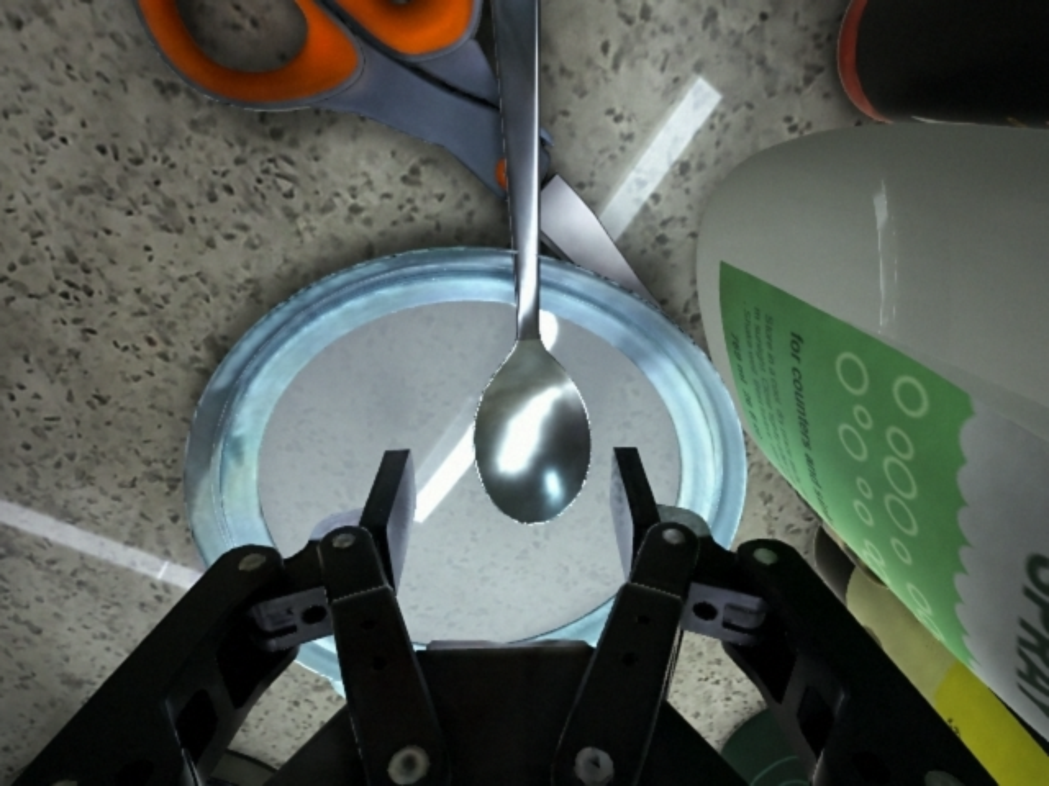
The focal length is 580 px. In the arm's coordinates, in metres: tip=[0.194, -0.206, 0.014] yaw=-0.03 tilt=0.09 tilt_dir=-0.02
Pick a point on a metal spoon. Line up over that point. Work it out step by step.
Metal spoon: at (546, 424)
Going straight down, the gripper lands at: (508, 432)
Gap right in the image ≈ 0.013 m
Gap up in the image ≈ 0.002 m
Image right, in the arm's axes = (cos(yaw), sin(yaw)) = (cos(-0.03), sin(-0.03)) = (1.000, -0.030)
Image up, in the arm's axes = (-sin(yaw), cos(yaw)) = (0.030, 1.000)
Move = gap right * image right + gap up * image up = 0.013 * (1.000, -0.030) + 0.002 * (0.030, 1.000) = (0.013, 0.002) m
Goal = tip + move = (0.194, -0.206) + (0.013, 0.002) = (0.207, -0.204) m
Length of the move = sqrt(0.013^2 + 0.002^2) = 0.013 m
Lined up to begin with (within 0.02 m)? 0.013 < 0.02, so yes
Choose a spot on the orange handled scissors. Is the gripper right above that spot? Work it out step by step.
Orange handled scissors: at (372, 36)
Going straight down, the gripper lands at: (508, 432)
Gap right in the image ≈ -0.032 m
Gap up in the image ≈ 0.115 m
Image right, in the arm's axes = (cos(yaw), sin(yaw)) = (cos(-0.03), sin(-0.03)) = (1.000, -0.030)
Image up, in the arm's axes = (-sin(yaw), cos(yaw)) = (0.030, 1.000)
Move = gap right * image right + gap up * image up = -0.032 * (1.000, -0.030) + 0.115 * (0.030, 1.000) = (-0.029, 0.116) m
Goal = tip + move = (0.194, -0.206) + (-0.029, 0.116) = (0.165, -0.090) m
Length of the move = sqrt((-0.029)^2 + 0.116^2) = 0.120 m
Lined up (within 0.02 m)? 0.120 >= 0.02, so no
